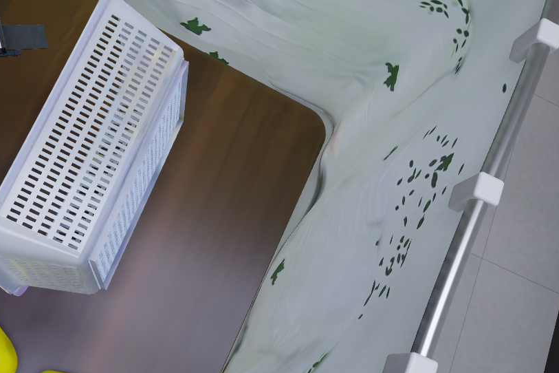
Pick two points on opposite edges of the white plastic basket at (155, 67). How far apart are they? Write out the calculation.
Real span ≈ 34.7 cm
Opposite edges: (24, 291), (162, 32)
Span in the image = √((162 - 24)² + (291 - 32)²) = 293 px
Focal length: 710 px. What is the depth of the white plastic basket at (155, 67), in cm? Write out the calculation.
Distance from the camera = focal length · real span / span in the image = 710 · 34.7 / 293 = 84.1 cm
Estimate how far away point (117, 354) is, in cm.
109.8
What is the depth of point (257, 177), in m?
1.22
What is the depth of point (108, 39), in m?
0.76
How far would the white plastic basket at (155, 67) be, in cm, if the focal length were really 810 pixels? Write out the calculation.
Distance from the camera = focal length · real span / span in the image = 810 · 34.7 / 293 = 95.9 cm
